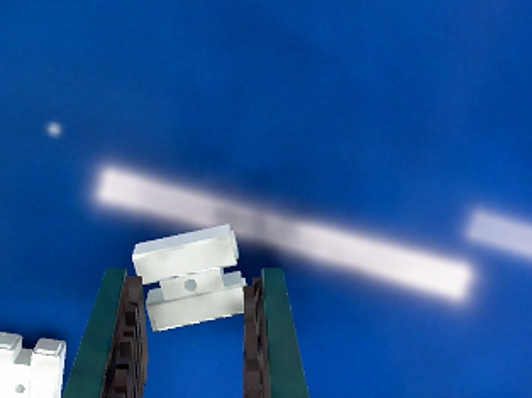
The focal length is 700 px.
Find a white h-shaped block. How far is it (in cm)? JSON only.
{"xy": [195, 300], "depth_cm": 14.3}
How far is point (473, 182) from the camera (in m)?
0.162
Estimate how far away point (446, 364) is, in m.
0.176
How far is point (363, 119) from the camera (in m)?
0.158
